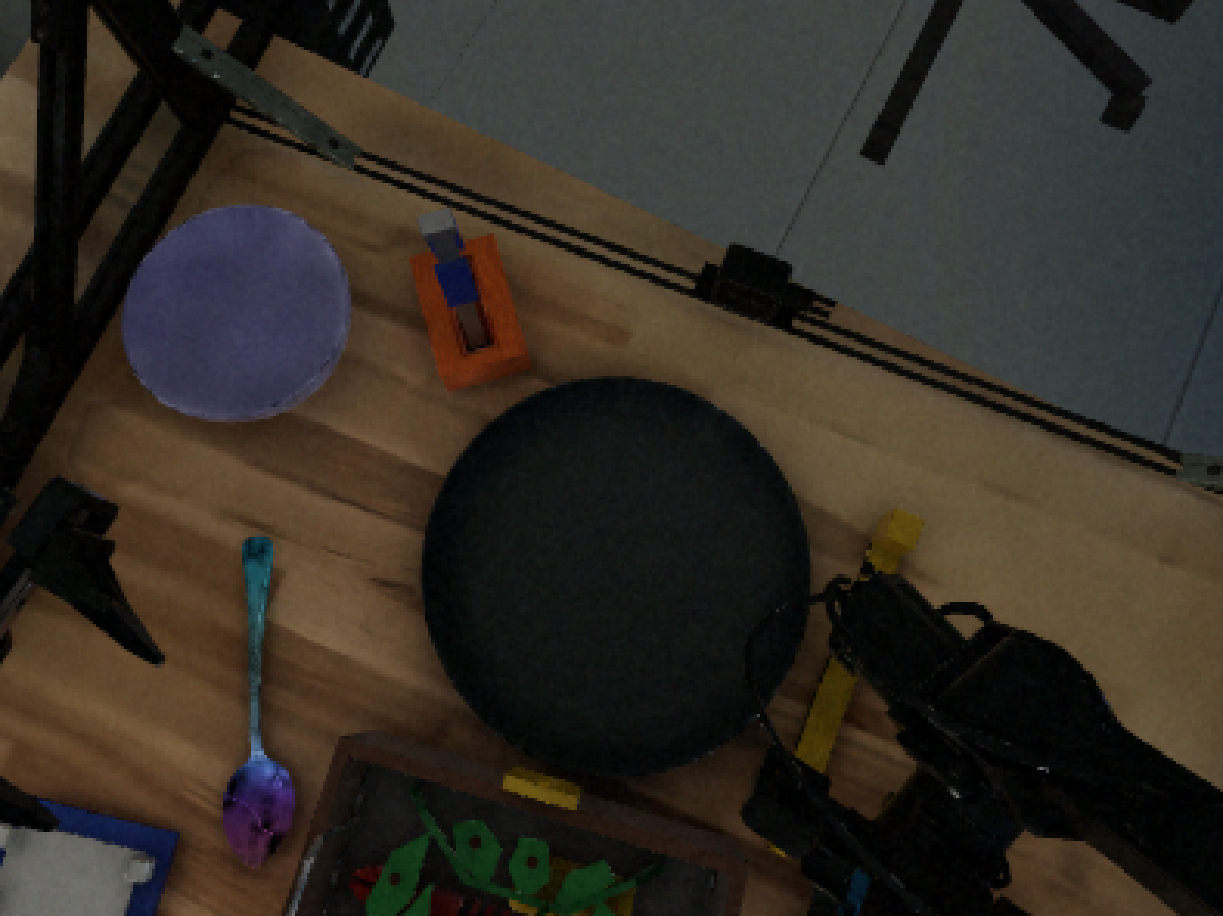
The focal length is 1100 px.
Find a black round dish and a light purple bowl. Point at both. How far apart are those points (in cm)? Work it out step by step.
Black round dish: at (603, 510), depth ≈ 74.4 cm
Light purple bowl: at (243, 299), depth ≈ 79.9 cm
Offset in the image plane ≈ 29.7 cm
Depth offset = 79.9 − 74.4 = 5.5 cm
Total distance = √(offset in the image plane² + depth offset²) = √(29.7² + 5.5²) = 30.2 cm
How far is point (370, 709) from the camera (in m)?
0.71
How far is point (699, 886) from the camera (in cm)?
63.0
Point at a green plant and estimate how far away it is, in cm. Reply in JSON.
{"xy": [588, 880], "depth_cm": 59.8}
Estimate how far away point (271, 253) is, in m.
0.79
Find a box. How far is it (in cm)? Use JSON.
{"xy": [470, 780], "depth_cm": 59.8}
